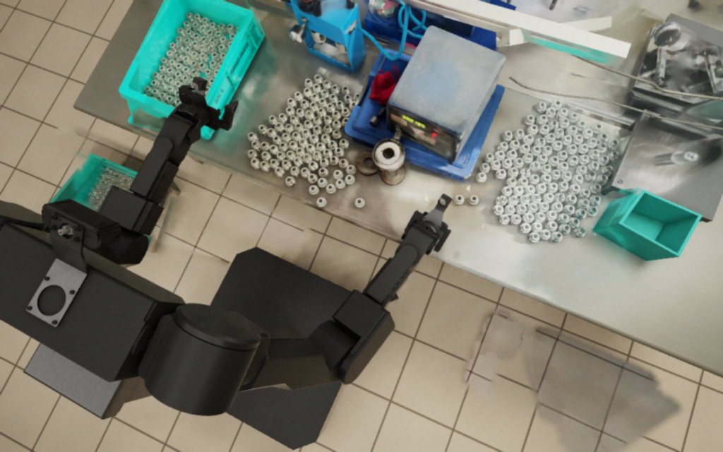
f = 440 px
Of pixel <147, 373> and pixel <215, 112>, which is a longer way from the camera? Tell me briefly. Answer: Pixel <215, 112> is farther.
Depth-wise, pixel <238, 388> or the teal crate near <630, 215>: which comes first? Tell me briefly. Answer: Pixel <238, 388> is closest.
What depth would a depth sensor at the camera report for pixel <82, 169> in feet? Tell me briefly. Answer: Approximately 6.4 feet.
Compute the norm of the vector from pixel <94, 174> to pixel <238, 388>. (in feet) Tell me briefly. Answer: 6.0 feet
Report the point-to-point distance between pixel <393, 75> and the teal crate near <630, 215>. (in feet) Tell me briefly. Answer: They're about 2.5 feet apart.
